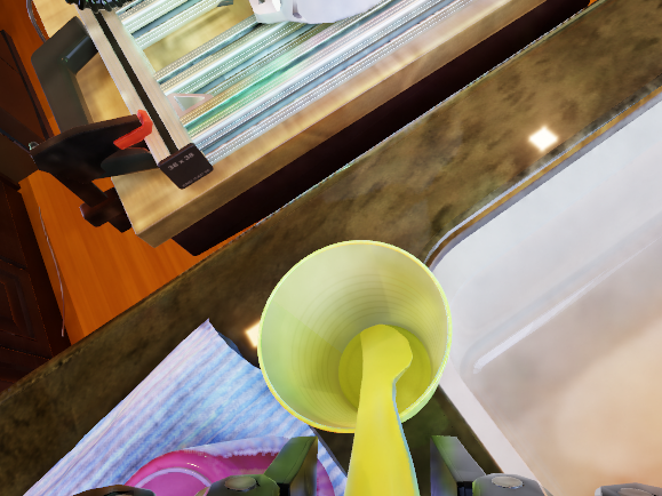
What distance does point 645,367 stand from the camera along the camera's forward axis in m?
0.389

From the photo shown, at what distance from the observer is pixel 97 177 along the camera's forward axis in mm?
448

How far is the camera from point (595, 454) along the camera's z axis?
1.197ft

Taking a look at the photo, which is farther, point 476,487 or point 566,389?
point 566,389

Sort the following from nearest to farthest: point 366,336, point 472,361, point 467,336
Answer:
point 366,336, point 467,336, point 472,361

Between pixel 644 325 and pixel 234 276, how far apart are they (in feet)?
1.284

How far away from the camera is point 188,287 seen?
30.2 centimetres

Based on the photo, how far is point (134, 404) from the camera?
0.243 metres

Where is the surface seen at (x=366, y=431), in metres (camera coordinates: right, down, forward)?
(0.012, 0.059, 0.138)

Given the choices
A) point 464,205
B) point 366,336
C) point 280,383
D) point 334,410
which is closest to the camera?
point 280,383

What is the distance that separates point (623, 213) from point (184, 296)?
36.3cm

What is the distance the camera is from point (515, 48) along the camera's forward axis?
0.534m

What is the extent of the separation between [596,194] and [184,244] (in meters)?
0.401

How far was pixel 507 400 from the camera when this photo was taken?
1.317ft

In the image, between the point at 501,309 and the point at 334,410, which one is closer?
the point at 334,410

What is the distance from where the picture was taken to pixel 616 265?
0.433 m

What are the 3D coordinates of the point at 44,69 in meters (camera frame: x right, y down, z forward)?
(-0.312, -0.194, 0.529)

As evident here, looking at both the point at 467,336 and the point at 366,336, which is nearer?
the point at 366,336

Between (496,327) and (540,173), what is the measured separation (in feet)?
0.619

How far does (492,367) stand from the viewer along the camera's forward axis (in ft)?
1.372

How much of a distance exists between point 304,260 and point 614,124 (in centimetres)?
23.3

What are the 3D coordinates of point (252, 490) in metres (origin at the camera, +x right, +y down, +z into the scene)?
(-0.013, 0.040, 0.072)

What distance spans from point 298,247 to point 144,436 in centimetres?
13.7
